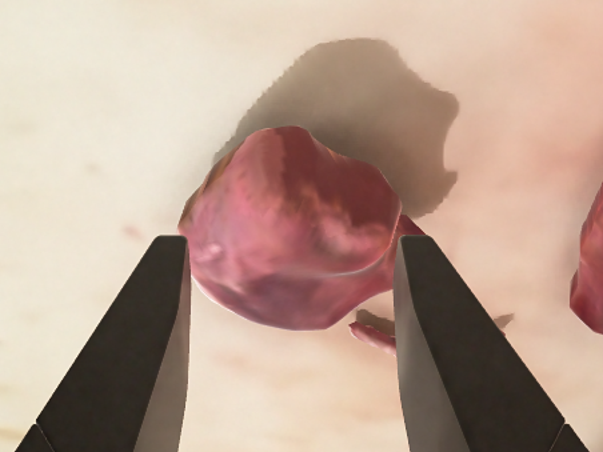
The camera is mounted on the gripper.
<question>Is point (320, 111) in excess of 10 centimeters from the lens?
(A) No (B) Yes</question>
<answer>(B) Yes</answer>
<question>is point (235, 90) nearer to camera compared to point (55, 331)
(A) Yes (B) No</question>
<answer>(A) Yes</answer>
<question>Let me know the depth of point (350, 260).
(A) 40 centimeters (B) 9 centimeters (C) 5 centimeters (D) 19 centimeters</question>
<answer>(D) 19 centimeters</answer>
